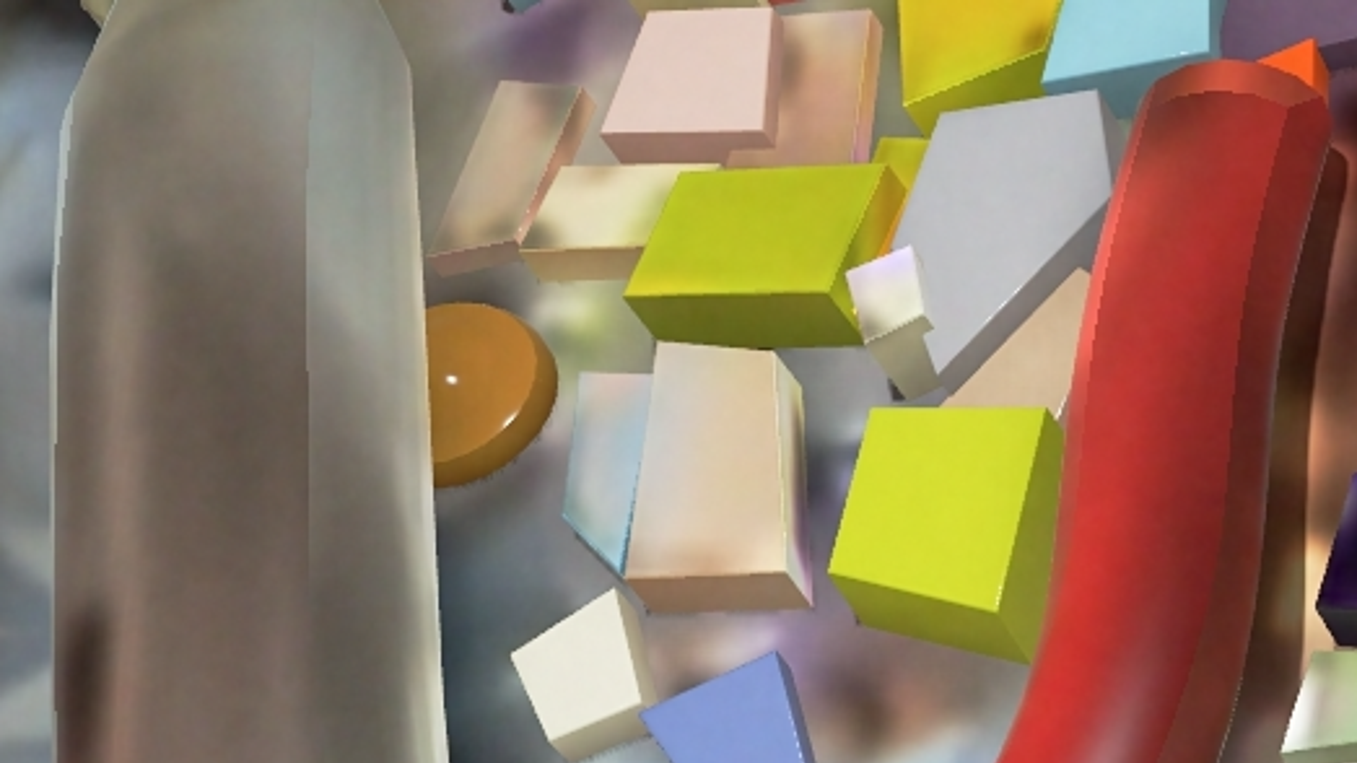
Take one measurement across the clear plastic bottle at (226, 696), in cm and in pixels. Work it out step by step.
Physical span ≈ 2.9 cm
Edges: (52, 697), (443, 695)
Apparent span = √((443 − 52)² + (697 − 695)²) = 391 px
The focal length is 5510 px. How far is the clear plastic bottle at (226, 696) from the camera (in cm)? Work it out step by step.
Distance = focal length × physical span ÷ apparent span = 5510 × 2.9 ÷ 391 = 40.9 cm
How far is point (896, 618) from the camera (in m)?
0.426
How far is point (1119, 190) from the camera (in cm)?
42.5
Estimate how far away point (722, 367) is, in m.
0.435
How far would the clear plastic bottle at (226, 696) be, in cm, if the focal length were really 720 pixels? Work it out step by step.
Distance = focal length × physical span ÷ apparent span = 720 × 2.9 ÷ 391 = 5.3 cm
